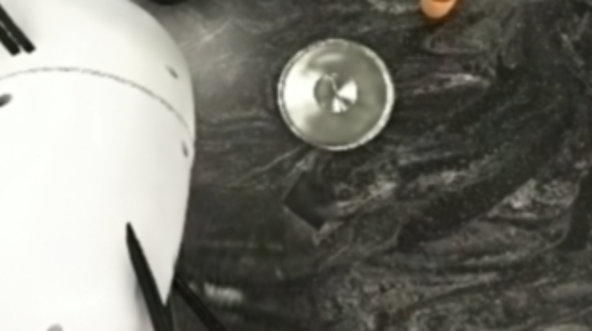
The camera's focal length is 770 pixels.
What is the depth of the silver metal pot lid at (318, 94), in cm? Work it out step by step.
Actual size ~ 12.2 cm
Edges: (278, 94), (394, 94)
Apparent size = 394 - 278 = 116 px
Distance = focal length * actual size / apparent size = 770 * 12.2 / 116 = 81.0 cm
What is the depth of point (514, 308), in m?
0.744
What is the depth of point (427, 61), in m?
0.823
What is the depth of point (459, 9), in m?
0.834
